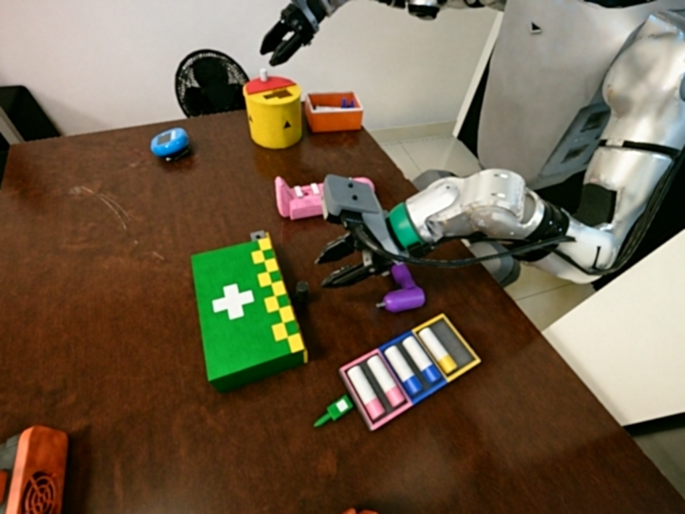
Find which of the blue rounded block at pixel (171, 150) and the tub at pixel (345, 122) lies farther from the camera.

the tub

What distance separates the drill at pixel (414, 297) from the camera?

approx. 464 millimetres

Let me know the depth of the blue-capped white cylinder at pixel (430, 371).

approx. 408 millimetres

